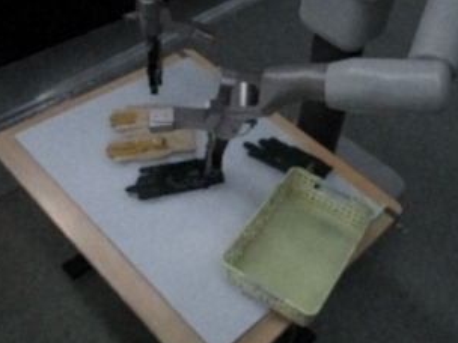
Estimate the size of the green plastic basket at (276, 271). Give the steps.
Real size ≈ 28.5 cm
Edges: (259, 300), (330, 183)
Size in pixels = √((330 - 259)² + (300 - 183)²) = 137 px
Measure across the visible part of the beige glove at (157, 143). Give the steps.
Real size ≈ 20.2 cm
Edges: (105, 147), (195, 141)
Size in pixels = √((195 - 105)² + (147 - 141)²) = 90 px
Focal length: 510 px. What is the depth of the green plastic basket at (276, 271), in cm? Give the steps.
Distance from the camera = focal length × real size / size in pixels = 510 × 28.5 / 137 = 106.1 cm
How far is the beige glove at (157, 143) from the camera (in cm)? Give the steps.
Distance from the camera = focal length × real size / size in pixels = 510 × 20.2 / 90 = 114.5 cm
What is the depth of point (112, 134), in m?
1.230
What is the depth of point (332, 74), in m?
0.829
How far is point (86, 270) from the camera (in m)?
1.620
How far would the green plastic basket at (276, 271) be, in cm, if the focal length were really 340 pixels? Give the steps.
Distance from the camera = focal length × real size / size in pixels = 340 × 28.5 / 137 = 70.7 cm
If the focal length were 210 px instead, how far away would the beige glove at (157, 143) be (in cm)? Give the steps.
Distance from the camera = focal length × real size / size in pixels = 210 × 20.2 / 90 = 47.1 cm
